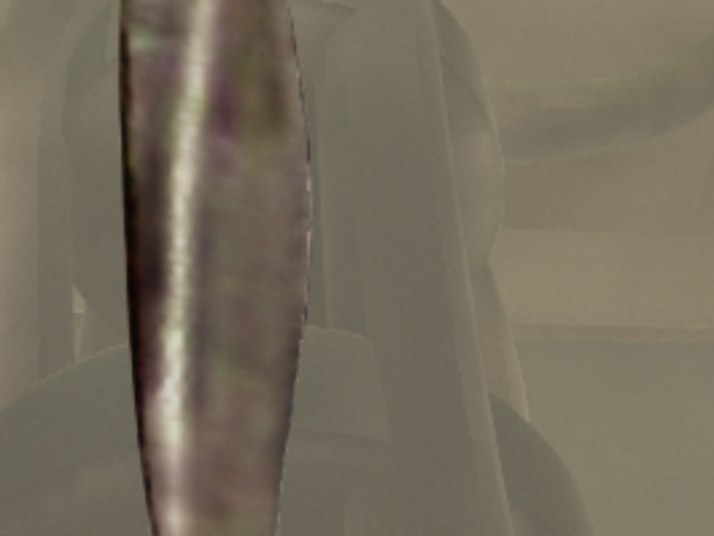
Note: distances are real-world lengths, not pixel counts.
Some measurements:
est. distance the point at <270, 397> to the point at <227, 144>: 1.8 cm.
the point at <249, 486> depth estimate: 12.0 cm.
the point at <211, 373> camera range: 11.5 cm.
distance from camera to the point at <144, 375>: 11.5 cm.
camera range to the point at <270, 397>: 11.6 cm.
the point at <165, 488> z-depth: 12.0 cm.
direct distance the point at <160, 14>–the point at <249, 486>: 3.3 cm.
